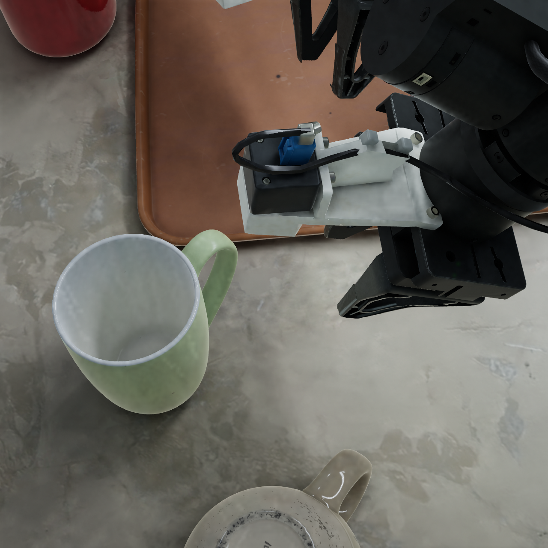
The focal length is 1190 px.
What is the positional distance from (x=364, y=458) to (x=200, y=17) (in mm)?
390

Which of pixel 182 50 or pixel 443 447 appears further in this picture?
pixel 182 50

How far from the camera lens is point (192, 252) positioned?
2.282 ft

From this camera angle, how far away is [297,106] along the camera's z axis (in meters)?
0.85

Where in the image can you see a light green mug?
(159, 333)

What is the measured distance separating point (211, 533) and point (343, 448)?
5.28 inches

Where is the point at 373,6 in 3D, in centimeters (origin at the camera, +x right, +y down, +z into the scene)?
(4.2, -11.3, 50.6)

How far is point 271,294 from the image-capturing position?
78.6 centimetres

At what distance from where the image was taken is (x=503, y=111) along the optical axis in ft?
1.60

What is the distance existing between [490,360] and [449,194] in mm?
225

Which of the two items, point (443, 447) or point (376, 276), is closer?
point (376, 276)

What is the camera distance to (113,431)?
0.75 meters

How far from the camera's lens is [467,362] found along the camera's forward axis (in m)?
0.75

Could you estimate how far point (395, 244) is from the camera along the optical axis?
569mm

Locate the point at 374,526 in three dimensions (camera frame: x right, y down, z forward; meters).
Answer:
(0.059, 0.149, 0.706)

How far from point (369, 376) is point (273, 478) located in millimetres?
89

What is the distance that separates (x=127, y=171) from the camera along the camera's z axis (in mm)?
843
